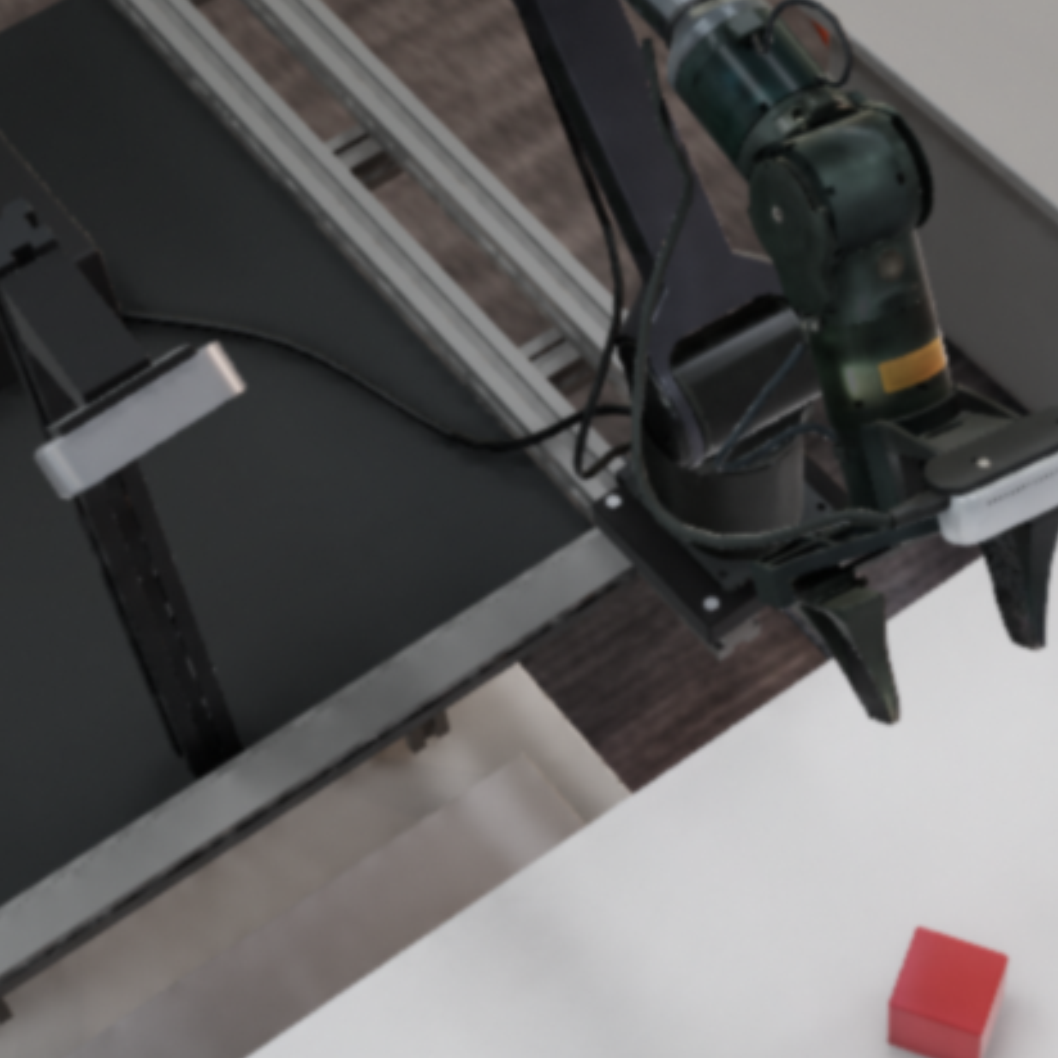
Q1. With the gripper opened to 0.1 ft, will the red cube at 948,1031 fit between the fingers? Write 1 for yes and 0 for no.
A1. 0

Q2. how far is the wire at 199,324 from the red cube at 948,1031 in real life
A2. 2 ft.

